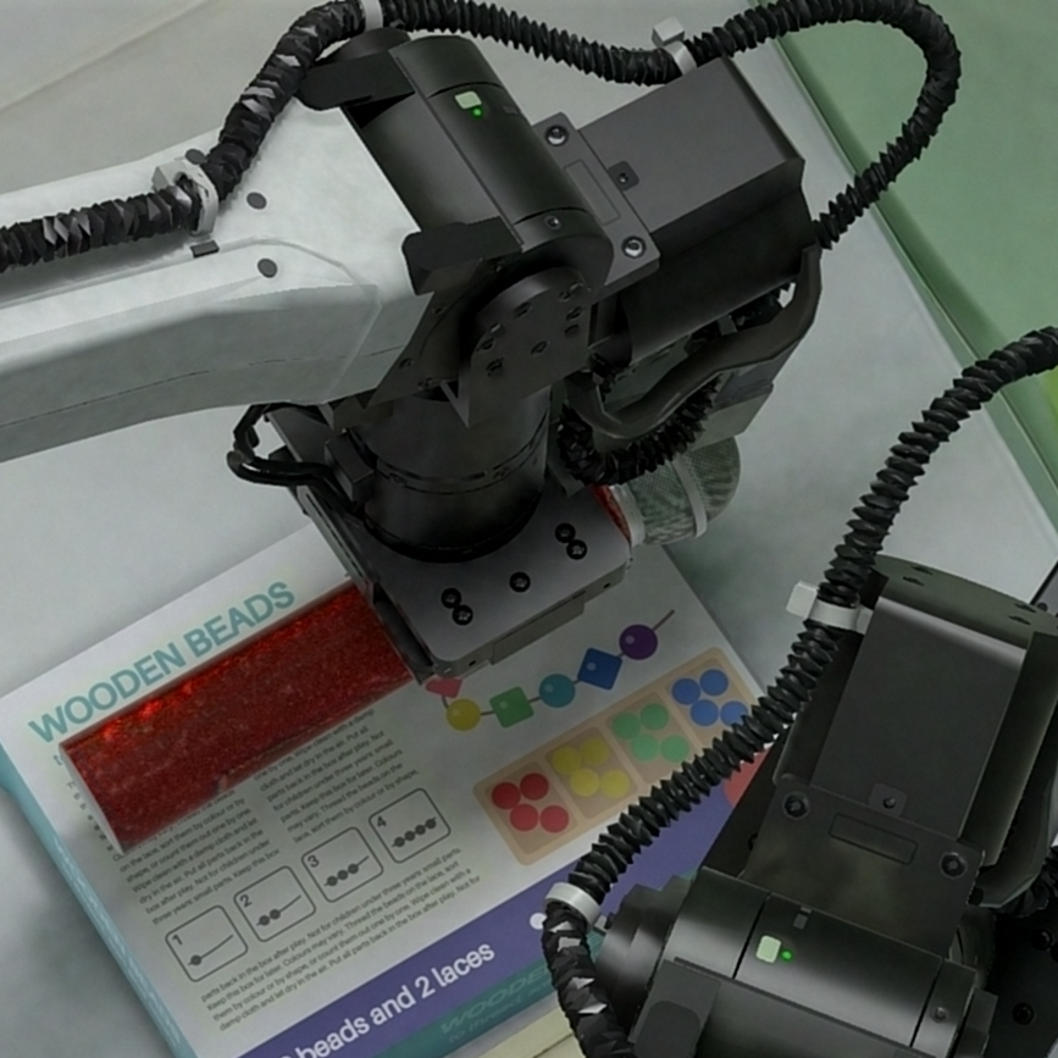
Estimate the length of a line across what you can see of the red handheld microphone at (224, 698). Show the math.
Actual span ≈ 3.7 cm
Endpoints: (202, 661), (266, 768)
Span in the image = √((266 − 202)² + (768 − 661)²) = 125 px
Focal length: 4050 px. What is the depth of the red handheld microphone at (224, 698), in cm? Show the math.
Distance = focal length × actual span ÷ span in the image = 4050 × 3.7 ÷ 125 = 119.9 cm
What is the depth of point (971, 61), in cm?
126.1
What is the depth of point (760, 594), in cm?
132.8
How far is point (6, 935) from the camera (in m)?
1.285
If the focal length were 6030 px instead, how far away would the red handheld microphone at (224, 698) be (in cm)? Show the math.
Distance = focal length × actual span ÷ span in the image = 6030 × 3.7 ÷ 125 = 178.5 cm
